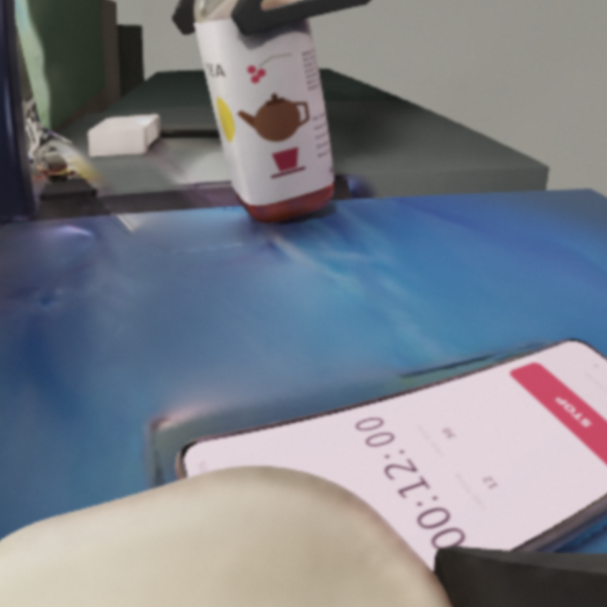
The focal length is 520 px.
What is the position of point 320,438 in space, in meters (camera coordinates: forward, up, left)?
(0.147, -0.039, -0.005)

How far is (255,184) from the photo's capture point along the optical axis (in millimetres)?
293

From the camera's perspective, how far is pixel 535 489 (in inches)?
5.02

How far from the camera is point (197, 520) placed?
5.8cm

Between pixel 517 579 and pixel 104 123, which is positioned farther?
pixel 104 123

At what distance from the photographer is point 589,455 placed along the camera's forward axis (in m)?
0.137

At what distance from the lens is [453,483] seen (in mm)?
132

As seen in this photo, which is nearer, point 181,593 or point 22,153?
point 181,593

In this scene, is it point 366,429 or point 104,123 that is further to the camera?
point 104,123

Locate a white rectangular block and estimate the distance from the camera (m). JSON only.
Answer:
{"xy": [136, 141], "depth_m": 0.467}

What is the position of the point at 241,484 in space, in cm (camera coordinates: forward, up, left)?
(6.3, -2.3, 0.7)

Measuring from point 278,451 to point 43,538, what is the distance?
9.3cm

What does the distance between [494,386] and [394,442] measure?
0.150 feet

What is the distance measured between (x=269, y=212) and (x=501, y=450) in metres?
0.206

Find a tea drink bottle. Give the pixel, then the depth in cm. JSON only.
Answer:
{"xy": [273, 87], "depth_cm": 26.2}

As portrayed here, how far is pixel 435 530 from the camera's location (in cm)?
11.8

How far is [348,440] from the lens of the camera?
0.147 meters

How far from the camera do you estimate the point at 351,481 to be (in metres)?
0.133

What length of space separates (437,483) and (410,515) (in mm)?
14
